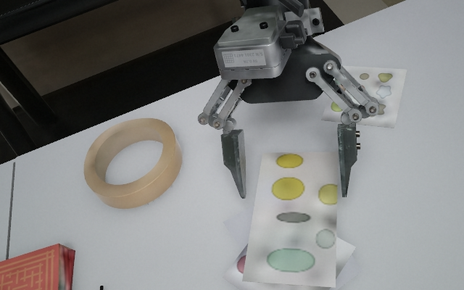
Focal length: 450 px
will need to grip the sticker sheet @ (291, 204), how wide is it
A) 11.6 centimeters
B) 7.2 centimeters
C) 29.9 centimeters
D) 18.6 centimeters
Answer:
B
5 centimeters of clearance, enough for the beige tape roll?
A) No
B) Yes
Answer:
A
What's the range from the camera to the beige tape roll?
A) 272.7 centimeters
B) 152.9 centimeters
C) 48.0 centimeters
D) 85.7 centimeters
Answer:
C
